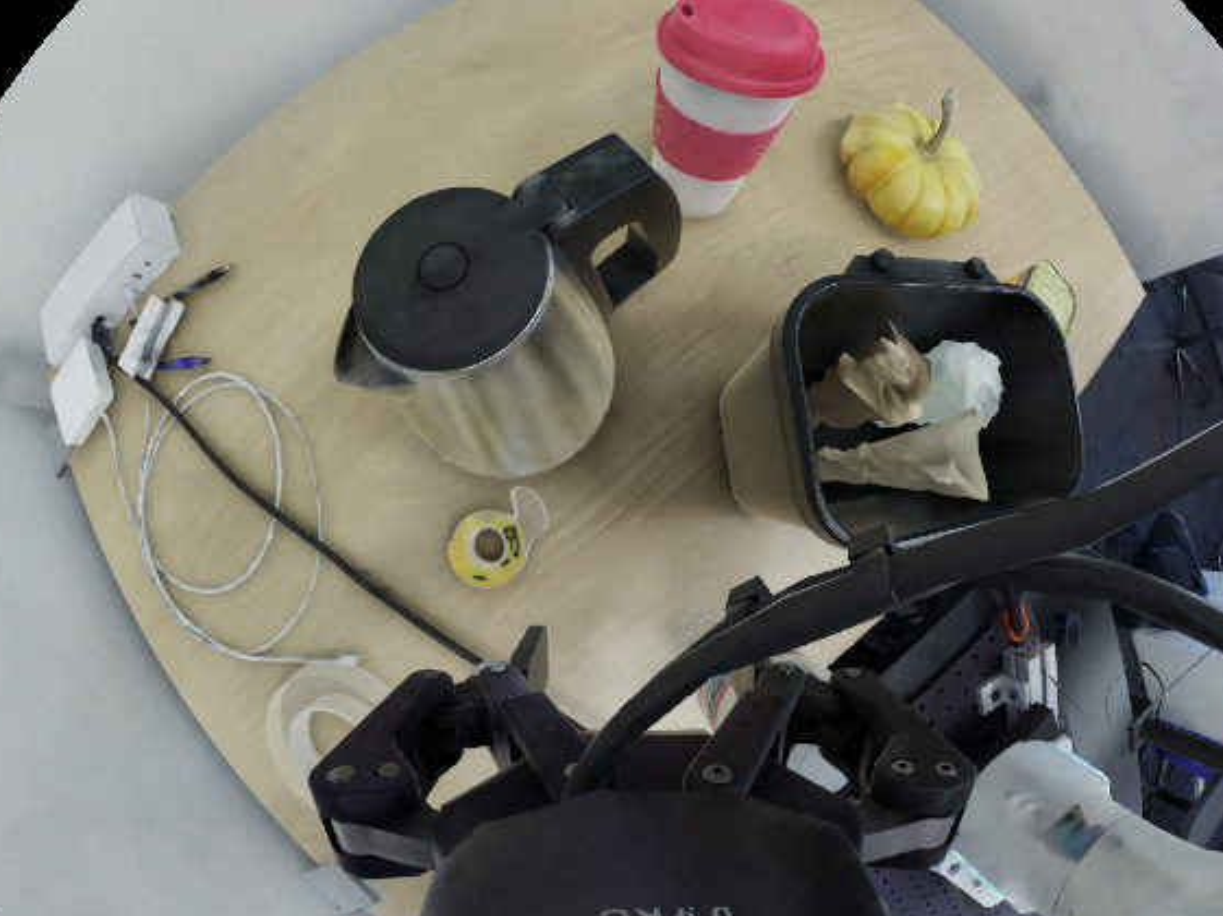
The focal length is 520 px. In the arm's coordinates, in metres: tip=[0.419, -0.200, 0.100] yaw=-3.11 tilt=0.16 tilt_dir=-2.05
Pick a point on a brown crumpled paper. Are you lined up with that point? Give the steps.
Brown crumpled paper: at (888, 380)
Where the gripper would land: (616, 578)
Error right in the picture ≈ 0.135 m
Error up in the picture ≈ 0.117 m
Picture right, in the arm's axes = (cos(yaw), sin(yaw)) = (cos(-3.11), sin(-3.11)) = (-1.000, -0.032)
Picture up, in the arm's axes = (-sin(yaw), cos(yaw)) = (0.032, -1.000)
Move = error right × picture right + error up × picture up = 0.135 × (-1.000, -0.032) + 0.117 × (0.032, -1.000) = (-0.131, -0.121) m
Goal = tip + move = (0.419, -0.200) + (-0.131, -0.121) = (0.288, -0.321) m
Length of the move = √((-0.131)² + (-0.121)²) = 0.178 m
Lined up (within 0.02 m)? 0.178 ≥ 0.02, so no
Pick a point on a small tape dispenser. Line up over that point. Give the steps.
Small tape dispenser: at (465, 552)
Where the gripper would land: (616, 578)
Error right in the picture ≈ -0.101 m
Error up in the picture ≈ 0.020 m
Picture right, in the arm's axes = (cos(yaw), sin(yaw)) = (cos(-3.11), sin(-3.11)) = (-1.000, -0.032)
Picture up, in the arm's axes = (-sin(yaw), cos(yaw)) = (0.032, -1.000)
Move = error right × picture right + error up × picture up = -0.101 × (-1.000, -0.032) + 0.020 × (0.032, -1.000) = (0.102, -0.017) m
Goal = tip + move = (0.419, -0.200) + (0.102, -0.017) = (0.521, -0.217) m
Length of the move = √(0.102² + (-0.017)²) = 0.103 m
Lined up to begin with (within 0.02 m)? 0.103 ≥ 0.02, so no
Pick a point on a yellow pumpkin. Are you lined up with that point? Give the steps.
Yellow pumpkin: at (938, 193)
Where the gripper would land: (616, 578)
Error right in the picture ≈ 0.260 m
Error up in the picture ≈ 0.309 m
Picture right, in the arm's axes = (cos(yaw), sin(yaw)) = (cos(-3.11), sin(-3.11)) = (-1.000, -0.032)
Picture up, in the arm's axes = (-sin(yaw), cos(yaw)) = (0.032, -1.000)
Move = error right × picture right + error up × picture up = 0.260 × (-1.000, -0.032) + 0.309 × (0.032, -1.000) = (-0.250, -0.317) m
Goal = tip + move = (0.419, -0.200) + (-0.250, -0.317) = (0.169, -0.517) m
Length of the move = √((-0.250)² + (-0.317)²) = 0.404 m
Lined up (within 0.02 m)? 0.404 ≥ 0.02, so no
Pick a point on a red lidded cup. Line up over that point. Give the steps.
Red lidded cup: at (759, 38)
Where the gripper would land: (616, 578)
Error right in the picture ≈ 0.063 m
Error up in the picture ≈ 0.291 m
Picture right, in the arm's axes = (cos(yaw), sin(yaw)) = (cos(-3.11), sin(-3.11)) = (-1.000, -0.032)
Picture up, in the arm's axes = (-sin(yaw), cos(yaw)) = (0.032, -1.000)
Move = error right × picture right + error up × picture up = 0.063 × (-1.000, -0.032) + 0.291 × (0.032, -1.000) = (-0.054, -0.293) m
Goal = tip + move = (0.419, -0.200) + (-0.054, -0.293) = (0.365, -0.493) m
Length of the move = √((-0.054)² + (-0.293)²) = 0.298 m
Lined up to begin with (within 0.02 m)? 0.298 ≥ 0.02, so no
